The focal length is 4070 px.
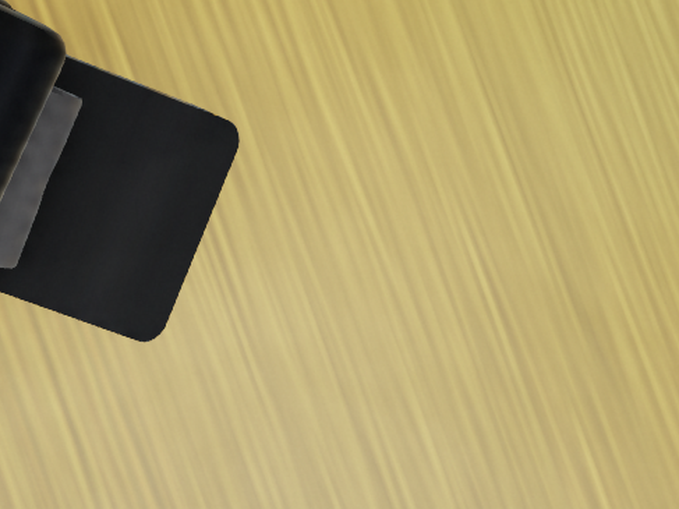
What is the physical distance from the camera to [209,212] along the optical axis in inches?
14.60

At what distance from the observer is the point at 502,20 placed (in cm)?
89.8

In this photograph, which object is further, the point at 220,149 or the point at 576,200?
the point at 576,200

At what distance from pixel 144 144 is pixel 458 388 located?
52.8 cm

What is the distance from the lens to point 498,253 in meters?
0.891

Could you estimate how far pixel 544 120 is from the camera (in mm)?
896

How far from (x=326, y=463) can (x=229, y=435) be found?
0.022 m

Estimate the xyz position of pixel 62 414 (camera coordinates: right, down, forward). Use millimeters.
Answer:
(-60, 35, 880)

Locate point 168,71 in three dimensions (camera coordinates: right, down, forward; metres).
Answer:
(-0.038, -0.040, 0.891)

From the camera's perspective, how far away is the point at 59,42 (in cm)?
31.7

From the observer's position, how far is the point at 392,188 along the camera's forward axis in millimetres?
891

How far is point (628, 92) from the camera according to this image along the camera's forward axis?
89.8cm

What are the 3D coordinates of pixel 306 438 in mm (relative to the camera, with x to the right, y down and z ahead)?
(-7, 40, 884)

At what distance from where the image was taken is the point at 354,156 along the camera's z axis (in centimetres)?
89.2

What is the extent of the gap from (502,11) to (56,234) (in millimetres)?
546

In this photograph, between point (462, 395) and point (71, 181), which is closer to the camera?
point (71, 181)

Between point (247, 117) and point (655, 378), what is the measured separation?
0.347 ft

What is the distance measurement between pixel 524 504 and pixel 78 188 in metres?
0.534

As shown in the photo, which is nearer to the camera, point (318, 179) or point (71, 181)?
point (71, 181)

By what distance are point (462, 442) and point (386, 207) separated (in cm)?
5.4

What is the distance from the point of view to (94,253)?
362 mm
